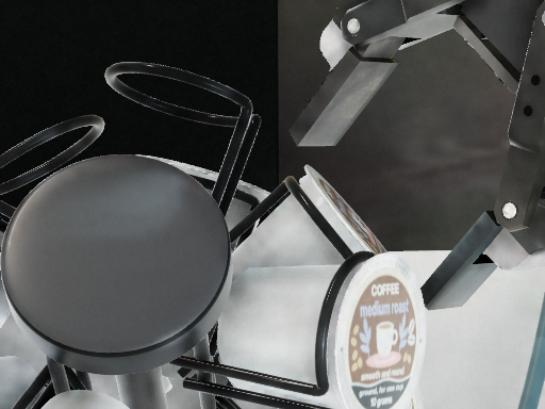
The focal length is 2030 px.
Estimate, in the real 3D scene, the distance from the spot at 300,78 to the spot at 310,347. 4.9 feet
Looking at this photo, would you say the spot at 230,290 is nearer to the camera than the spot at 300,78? Yes
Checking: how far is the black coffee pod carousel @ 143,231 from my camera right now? 1.9 feet
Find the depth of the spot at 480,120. 6.6 feet
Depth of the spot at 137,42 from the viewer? 6.8 feet
